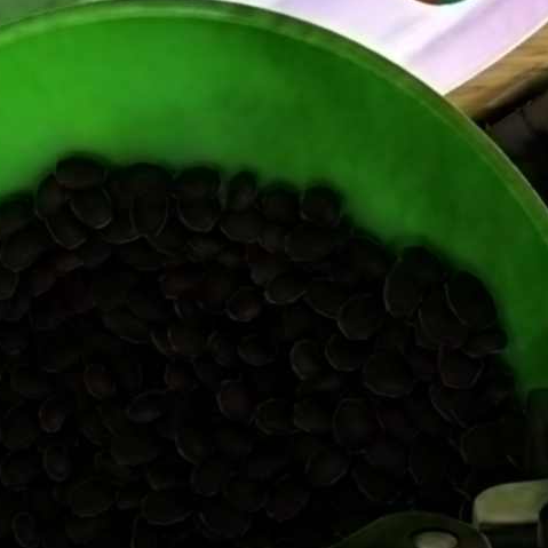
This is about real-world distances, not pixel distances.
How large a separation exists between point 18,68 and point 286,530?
93 mm

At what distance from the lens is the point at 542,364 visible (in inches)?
7.06

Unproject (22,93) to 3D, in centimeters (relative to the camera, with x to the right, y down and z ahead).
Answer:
(-4.2, -3.0, 20.1)

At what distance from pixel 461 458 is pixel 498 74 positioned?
17.50 inches

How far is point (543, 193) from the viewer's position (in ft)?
2.096

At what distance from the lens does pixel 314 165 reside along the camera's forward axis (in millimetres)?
206

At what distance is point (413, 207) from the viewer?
19.5 centimetres

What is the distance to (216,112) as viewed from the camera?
7.99 inches

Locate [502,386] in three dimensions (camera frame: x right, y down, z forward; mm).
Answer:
(38, 19, 191)

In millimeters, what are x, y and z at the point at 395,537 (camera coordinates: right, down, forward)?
(13, 28, 120)

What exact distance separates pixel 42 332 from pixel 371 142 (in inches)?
3.16

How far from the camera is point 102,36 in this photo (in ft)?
0.621

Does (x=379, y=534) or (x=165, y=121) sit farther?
(x=165, y=121)

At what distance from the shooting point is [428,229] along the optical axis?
0.196m

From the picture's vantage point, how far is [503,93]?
0.657m

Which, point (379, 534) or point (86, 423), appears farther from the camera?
point (86, 423)

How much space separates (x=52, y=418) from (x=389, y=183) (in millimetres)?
80

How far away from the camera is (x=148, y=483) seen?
22.4 centimetres

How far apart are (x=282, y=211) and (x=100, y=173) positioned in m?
0.033

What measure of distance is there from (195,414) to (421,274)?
5.4 centimetres
